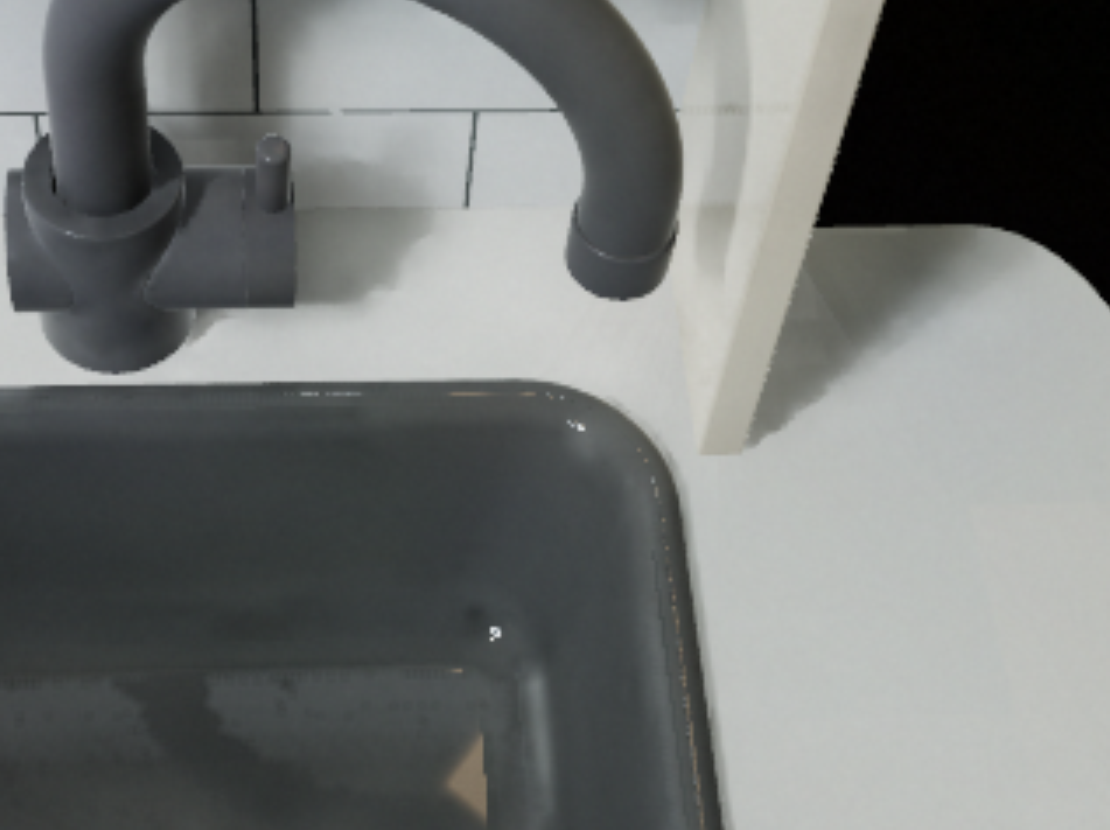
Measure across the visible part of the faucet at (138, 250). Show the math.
Physical size ≈ 5.0 cm
Opposite edges: (7, 259), (244, 243)
Size in the image = √((244 − 7)² + (259 − 243)²) = 238 px
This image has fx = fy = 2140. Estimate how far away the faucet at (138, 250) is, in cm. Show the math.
Depth = focal length × physical size / size in the image = 2140 × 5.0 / 238 = 45.0 cm
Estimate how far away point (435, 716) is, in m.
0.506
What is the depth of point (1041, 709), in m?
0.446
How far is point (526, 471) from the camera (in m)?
0.486
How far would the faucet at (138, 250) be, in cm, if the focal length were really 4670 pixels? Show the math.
Depth = focal length × physical size / size in the image = 4670 × 5.0 / 238 = 98.1 cm
